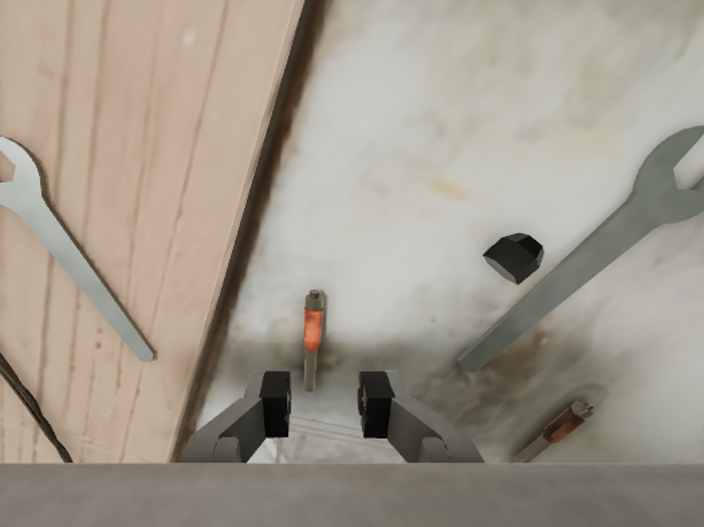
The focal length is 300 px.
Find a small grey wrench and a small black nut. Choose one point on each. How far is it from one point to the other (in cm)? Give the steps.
Small grey wrench: pixel (67, 251), depth ≈ 12.0 cm
Small black nut: pixel (522, 259), depth ≈ 12.5 cm
Gap across the image ≈ 18.7 cm
Depth gap = 12.5 - 12.0 = 0.5 cm
Distance = sqrt(gap across the image^2 + depth gap^2) = sqrt(18.7^2 + 0.5^2) = 18.7 cm
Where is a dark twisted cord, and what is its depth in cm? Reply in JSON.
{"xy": [66, 456], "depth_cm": 15.6}
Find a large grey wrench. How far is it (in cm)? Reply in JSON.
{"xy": [652, 185], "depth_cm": 13.0}
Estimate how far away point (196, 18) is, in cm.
9.6
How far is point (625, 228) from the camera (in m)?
0.137
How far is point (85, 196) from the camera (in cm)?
11.5
